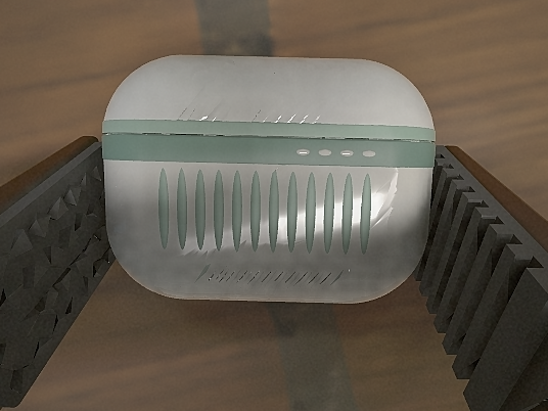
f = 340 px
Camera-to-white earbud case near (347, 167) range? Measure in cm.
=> 5.4
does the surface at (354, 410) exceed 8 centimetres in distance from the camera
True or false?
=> True
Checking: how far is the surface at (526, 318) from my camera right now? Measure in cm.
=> 3.6
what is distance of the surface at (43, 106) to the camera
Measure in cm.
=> 9.7
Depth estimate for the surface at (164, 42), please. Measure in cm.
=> 9.3
